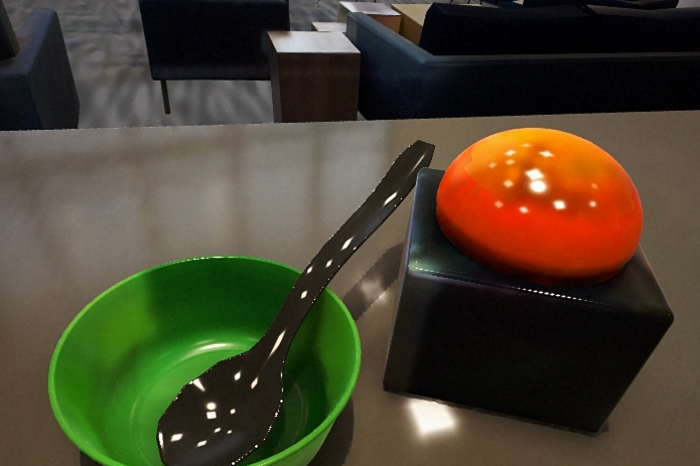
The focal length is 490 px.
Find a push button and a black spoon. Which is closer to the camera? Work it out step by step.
Push button: at (545, 208), depth ~ 18.2 cm
Black spoon: at (234, 429), depth ~ 20.8 cm
Comparison: 18.2 < 20.8
Answer: push button
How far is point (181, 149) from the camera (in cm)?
43.8
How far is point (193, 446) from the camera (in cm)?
20.0
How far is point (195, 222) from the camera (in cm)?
34.9
